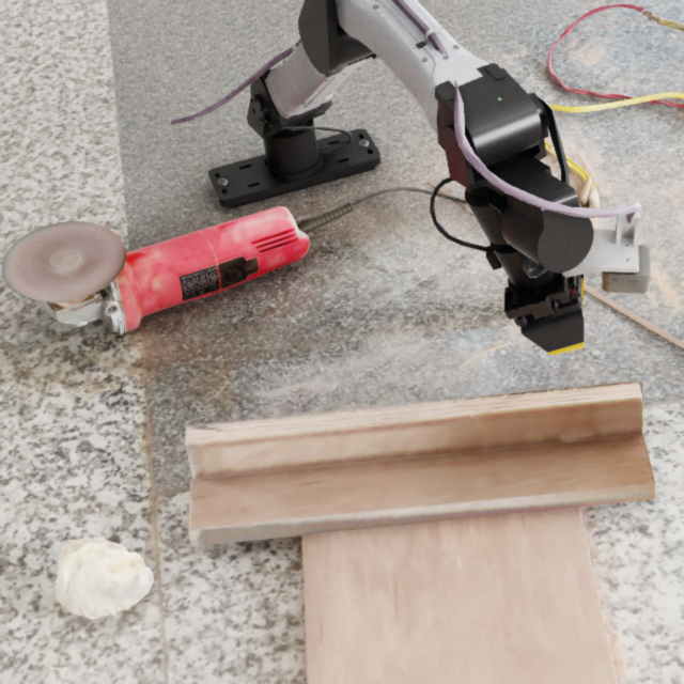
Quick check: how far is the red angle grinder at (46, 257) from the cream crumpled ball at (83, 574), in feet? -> 1.4
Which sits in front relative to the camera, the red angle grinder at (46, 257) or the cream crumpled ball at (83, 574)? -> cream crumpled ball
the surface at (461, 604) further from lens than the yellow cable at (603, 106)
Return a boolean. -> false
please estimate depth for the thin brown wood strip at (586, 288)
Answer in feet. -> 5.6
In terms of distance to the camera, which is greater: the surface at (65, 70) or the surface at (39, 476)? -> surface at (65, 70)
